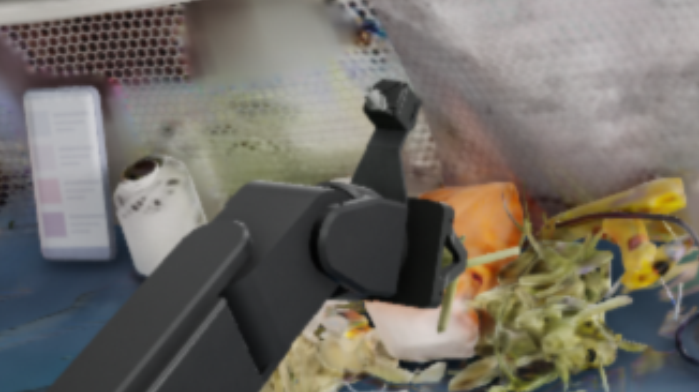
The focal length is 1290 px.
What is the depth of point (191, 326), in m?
0.649
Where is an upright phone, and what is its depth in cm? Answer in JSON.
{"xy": [78, 193], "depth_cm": 119.8}
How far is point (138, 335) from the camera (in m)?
0.638
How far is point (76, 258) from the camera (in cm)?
120.8
